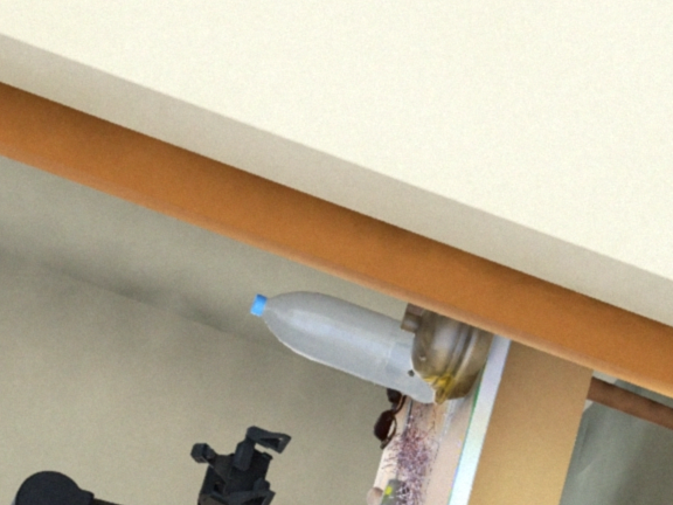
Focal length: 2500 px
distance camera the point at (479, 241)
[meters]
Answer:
3.32 m
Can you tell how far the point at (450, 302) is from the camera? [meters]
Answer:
3.33 m
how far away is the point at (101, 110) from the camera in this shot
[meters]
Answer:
3.29 m
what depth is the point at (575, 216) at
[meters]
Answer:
3.26 m
